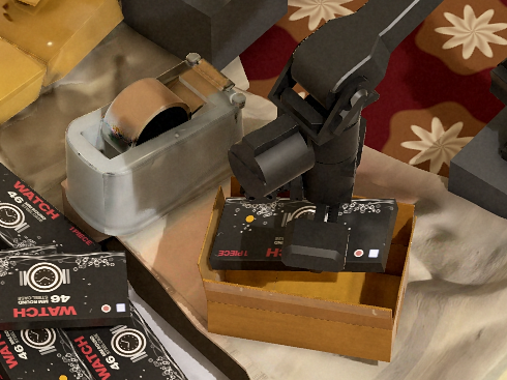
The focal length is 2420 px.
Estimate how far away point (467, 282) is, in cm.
257.3
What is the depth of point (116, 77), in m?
2.830
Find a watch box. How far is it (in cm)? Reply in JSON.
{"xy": [64, 284], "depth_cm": 254.7}
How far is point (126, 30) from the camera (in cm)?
287.9
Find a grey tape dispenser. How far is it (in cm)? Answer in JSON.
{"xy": [165, 133], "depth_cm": 256.7}
